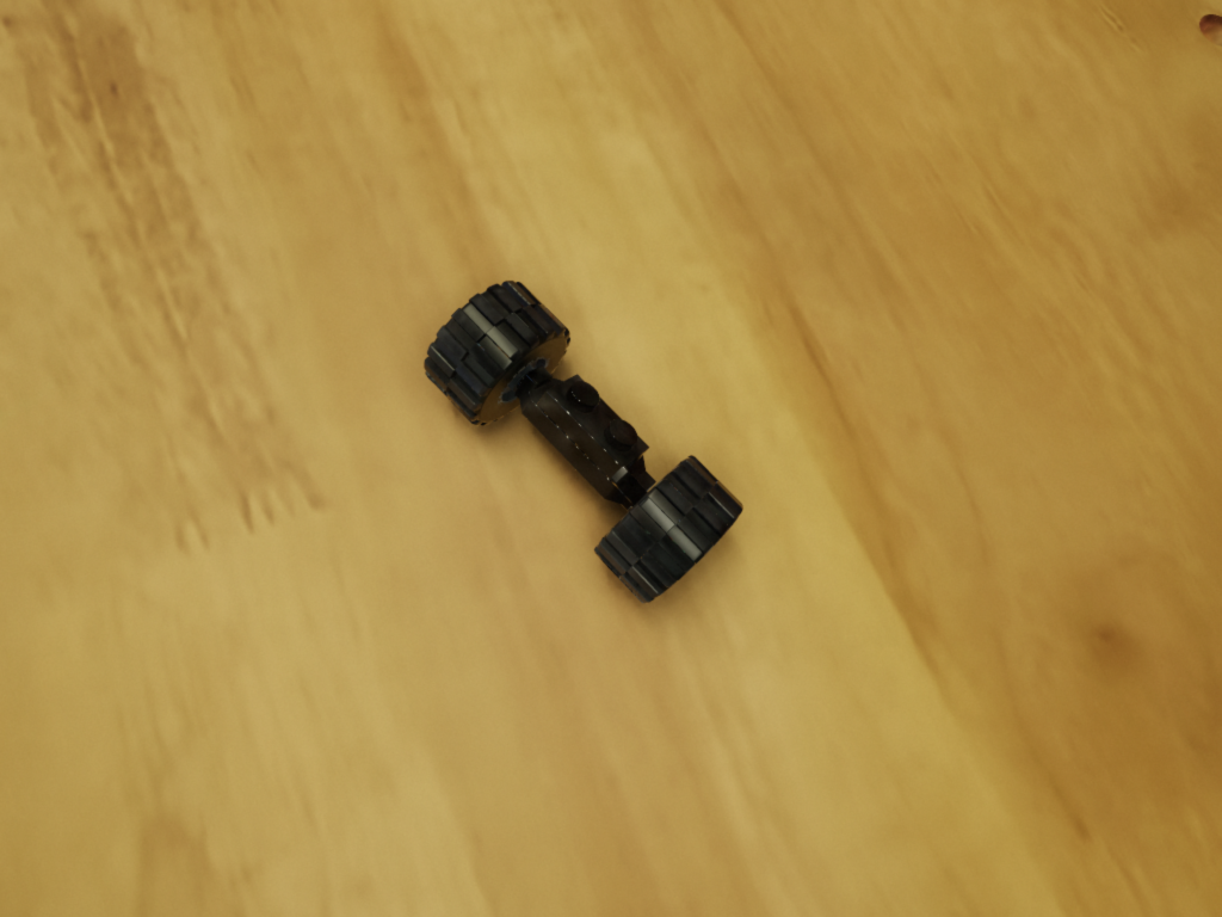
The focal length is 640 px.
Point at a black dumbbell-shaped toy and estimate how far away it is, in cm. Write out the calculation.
Location: (482, 377)
Edge pixels: (453, 314), (699, 559)
Span in the image = √((699 - 453)² + (559 - 314)²) = 347 px
True span ≈ 4.8 cm
Distance = focal length × true span / span in the image = 640 × 4.8 / 347 = 8.9 cm
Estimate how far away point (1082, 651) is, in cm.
10.9
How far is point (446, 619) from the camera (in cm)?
9.9
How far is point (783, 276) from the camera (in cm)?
12.1
